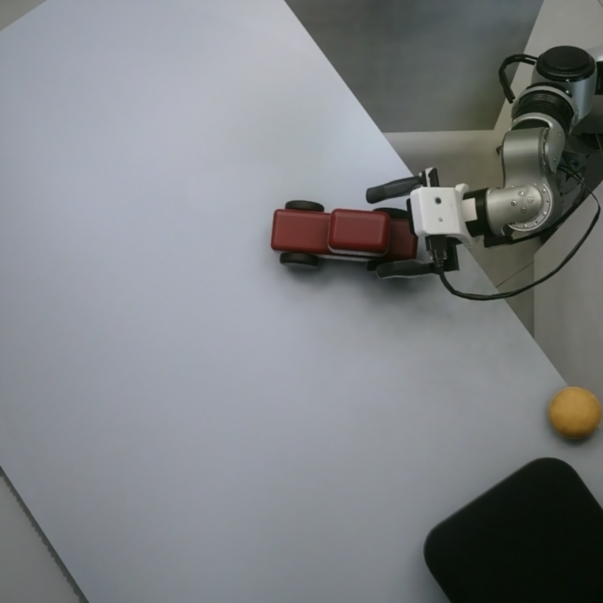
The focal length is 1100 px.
Compute the depth of the spot at pixel (428,445) in camera coordinates. [centimetres] A rough figure will do. Write numbers in words. one hundred twenty-five centimetres
Compute the depth of the bread roll @ (571,422) in camera coordinates. [centimetres] A rough figure will do. Write numbers in words. one hundred twenty-one centimetres
Compute the depth of the red toy vehicle @ (344,235) in camera coordinates. [centimetres] A rough figure will do. Write numbers in words. one hundred nineteen centimetres
Compute the depth of the spot at pixel (313,520) in camera coordinates. [centimetres] A rough figure will do. Write numbers in words. one hundred twenty-four centimetres
Compute the depth of the spot at pixel (375,424) in camera coordinates. [centimetres] A rough figure will do. Write numbers in words. one hundred twenty-five centimetres
